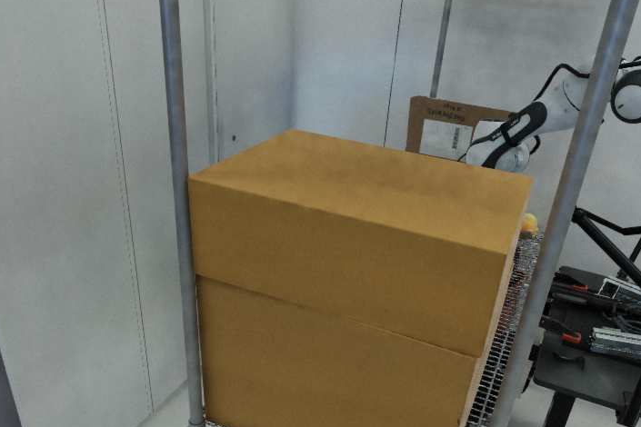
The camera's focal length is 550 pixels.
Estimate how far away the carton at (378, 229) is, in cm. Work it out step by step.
True span ≈ 44.6 cm
Opposite edges: (191, 174), (509, 268)
Span in the image = √((509 − 191)² + (268 − 174)²) = 332 px
Distance from the camera = focal length × true span ÷ span in the image = 550 × 44.6 ÷ 332 = 73.9 cm
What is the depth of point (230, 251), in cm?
78.7
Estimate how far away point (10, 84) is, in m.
1.145
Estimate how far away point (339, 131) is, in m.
2.144
